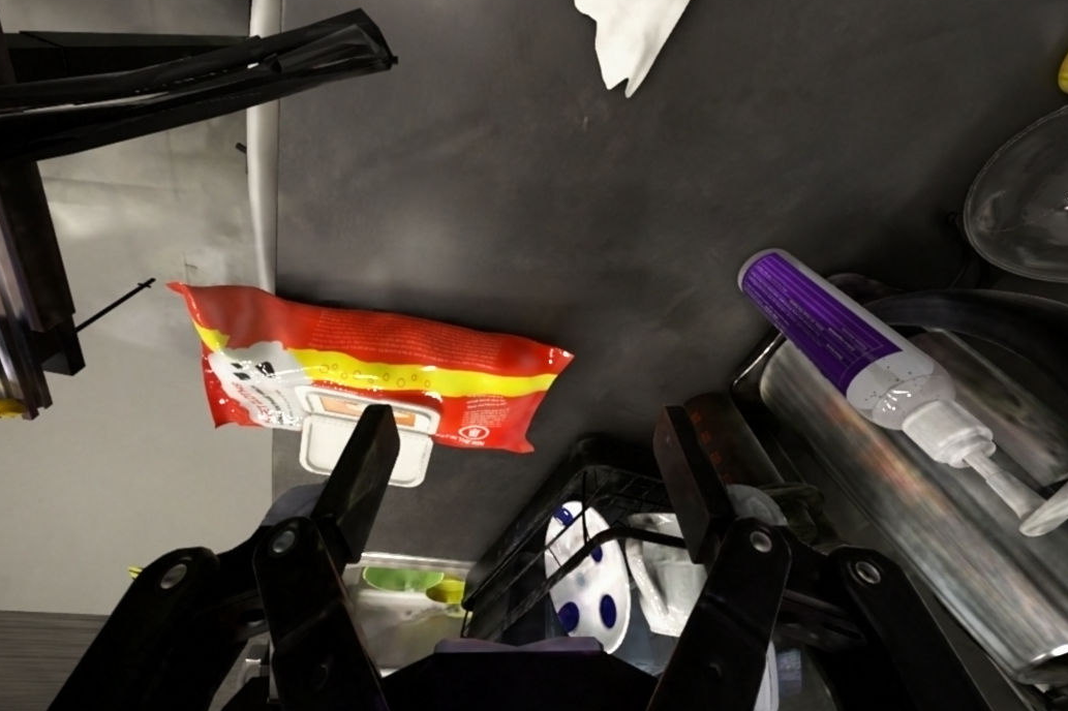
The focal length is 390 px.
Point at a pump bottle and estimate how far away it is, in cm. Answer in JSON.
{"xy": [916, 399], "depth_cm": 20.2}
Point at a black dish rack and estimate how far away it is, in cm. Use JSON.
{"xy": [565, 569], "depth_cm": 35.7}
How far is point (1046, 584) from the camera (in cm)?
19.7
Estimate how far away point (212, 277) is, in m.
1.24
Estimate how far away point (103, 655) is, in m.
0.07
